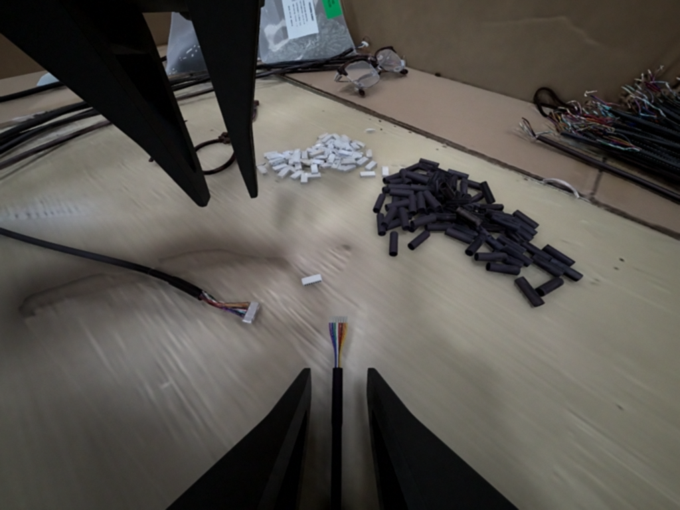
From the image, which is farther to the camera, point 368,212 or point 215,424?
point 368,212

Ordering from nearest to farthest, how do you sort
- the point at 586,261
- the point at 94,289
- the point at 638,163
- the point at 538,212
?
the point at 94,289
the point at 586,261
the point at 538,212
the point at 638,163

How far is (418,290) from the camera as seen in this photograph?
0.160 meters

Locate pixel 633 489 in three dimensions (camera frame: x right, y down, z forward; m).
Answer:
(0.131, 0.105, 0.104)

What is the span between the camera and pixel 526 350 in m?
0.138

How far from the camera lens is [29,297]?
0.152 meters

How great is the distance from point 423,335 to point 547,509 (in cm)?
8.3

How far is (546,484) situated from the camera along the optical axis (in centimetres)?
10.4

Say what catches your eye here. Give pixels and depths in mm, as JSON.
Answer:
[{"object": "black cable", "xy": [335, 465], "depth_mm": 102}, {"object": "eyeglasses", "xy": [386, 58], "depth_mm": 356}]

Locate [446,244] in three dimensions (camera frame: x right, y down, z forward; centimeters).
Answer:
(8.5, -0.8, 18.4)

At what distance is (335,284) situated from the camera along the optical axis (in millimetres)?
161

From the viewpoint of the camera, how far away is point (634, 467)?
4.27 inches

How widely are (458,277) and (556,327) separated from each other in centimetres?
6.3

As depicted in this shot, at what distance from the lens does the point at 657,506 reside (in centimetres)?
10.1

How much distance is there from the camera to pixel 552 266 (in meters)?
0.165

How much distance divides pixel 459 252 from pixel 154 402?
0.213 m

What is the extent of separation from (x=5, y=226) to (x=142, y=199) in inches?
3.85

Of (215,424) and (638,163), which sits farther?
(638,163)
